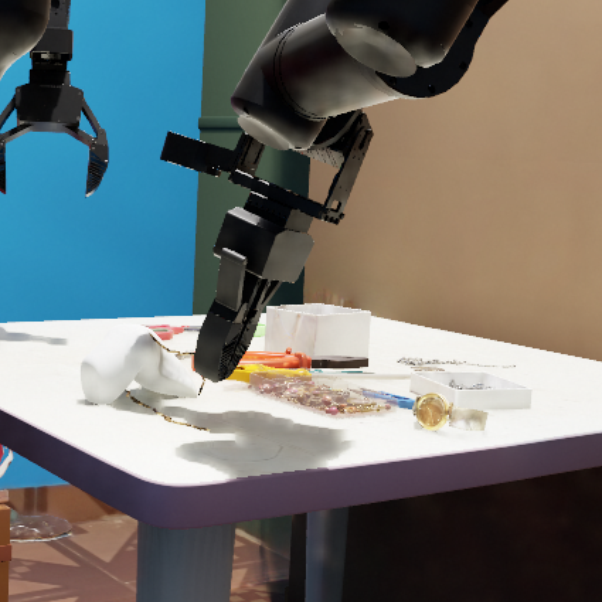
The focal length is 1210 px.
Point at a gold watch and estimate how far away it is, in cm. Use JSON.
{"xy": [475, 419], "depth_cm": 106.4}
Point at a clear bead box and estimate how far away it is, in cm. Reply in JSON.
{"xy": [305, 381], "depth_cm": 121.1}
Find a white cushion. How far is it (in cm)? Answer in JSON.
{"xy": [131, 354], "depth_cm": 113.6}
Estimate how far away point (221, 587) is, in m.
0.94
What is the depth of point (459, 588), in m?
1.77
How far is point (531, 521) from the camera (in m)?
1.65
